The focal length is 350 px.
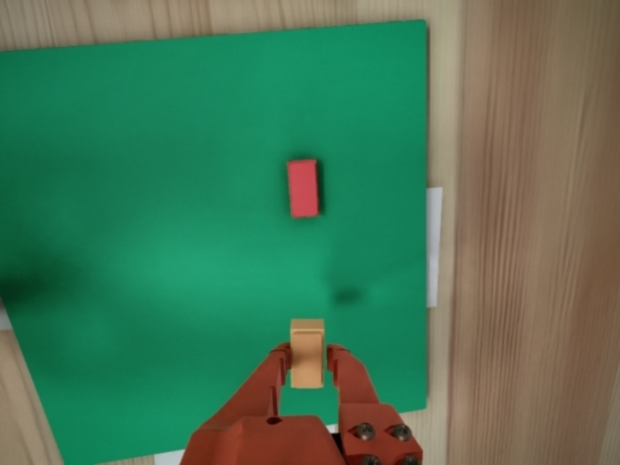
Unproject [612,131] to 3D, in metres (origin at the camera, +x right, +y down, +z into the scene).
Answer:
(0.194, -0.064, 0.224)

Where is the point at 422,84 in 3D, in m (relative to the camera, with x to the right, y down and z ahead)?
(0.062, -0.082, 0.194)

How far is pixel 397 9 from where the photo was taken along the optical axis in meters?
0.191

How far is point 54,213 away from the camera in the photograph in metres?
0.191

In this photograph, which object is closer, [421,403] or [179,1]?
[179,1]

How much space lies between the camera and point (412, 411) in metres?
0.268

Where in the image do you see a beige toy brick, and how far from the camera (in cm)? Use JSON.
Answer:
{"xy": [308, 360], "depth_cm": 16.5}

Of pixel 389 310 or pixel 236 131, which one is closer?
pixel 236 131

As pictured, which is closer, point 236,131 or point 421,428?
point 236,131

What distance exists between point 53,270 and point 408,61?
0.754 feet

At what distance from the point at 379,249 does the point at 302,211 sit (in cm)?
5.6

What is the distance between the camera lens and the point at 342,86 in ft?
0.622

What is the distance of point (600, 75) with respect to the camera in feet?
0.700

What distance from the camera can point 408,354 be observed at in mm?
242

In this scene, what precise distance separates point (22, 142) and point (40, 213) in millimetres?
37

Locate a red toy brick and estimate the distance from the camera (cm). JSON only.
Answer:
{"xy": [305, 180], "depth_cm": 19.2}

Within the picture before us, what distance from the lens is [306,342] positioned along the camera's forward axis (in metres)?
0.162

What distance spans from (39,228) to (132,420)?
13.6 cm

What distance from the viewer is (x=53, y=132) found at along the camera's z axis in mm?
180
